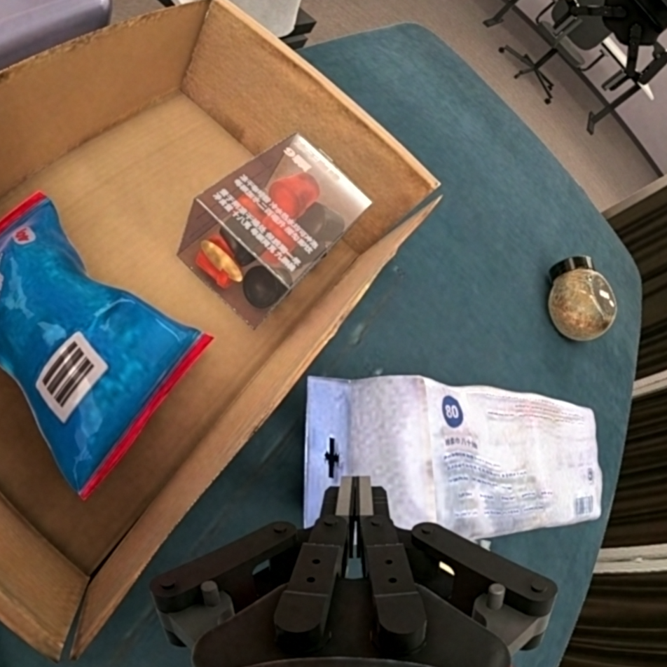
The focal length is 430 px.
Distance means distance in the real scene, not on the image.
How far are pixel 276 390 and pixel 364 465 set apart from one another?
74 millimetres

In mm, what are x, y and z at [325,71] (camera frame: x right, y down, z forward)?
(-15, -331, 479)

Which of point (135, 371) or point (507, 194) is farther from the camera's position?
point (507, 194)

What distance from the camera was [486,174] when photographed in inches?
22.09

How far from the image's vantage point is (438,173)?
1.656 ft

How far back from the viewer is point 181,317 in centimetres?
29.8

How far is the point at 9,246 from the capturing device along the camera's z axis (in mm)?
207

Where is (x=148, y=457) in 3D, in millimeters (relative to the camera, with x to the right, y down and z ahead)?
(-120, 81, 256)

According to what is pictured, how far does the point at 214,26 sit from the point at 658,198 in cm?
107.6

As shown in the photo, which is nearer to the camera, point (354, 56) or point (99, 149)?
point (99, 149)

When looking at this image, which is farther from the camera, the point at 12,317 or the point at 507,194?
the point at 507,194

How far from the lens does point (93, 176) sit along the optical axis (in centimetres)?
29.6

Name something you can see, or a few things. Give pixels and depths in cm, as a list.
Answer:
- clear box [240, 251]: 26.1 cm
- blue snack bag [83, 392]: 20.3 cm
- round jar [570, 302]: 47.1 cm

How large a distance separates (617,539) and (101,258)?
953 millimetres

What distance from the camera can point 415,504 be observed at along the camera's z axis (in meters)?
0.217

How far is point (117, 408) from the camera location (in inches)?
8.34

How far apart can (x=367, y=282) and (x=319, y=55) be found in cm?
41.4

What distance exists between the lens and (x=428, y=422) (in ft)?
0.753
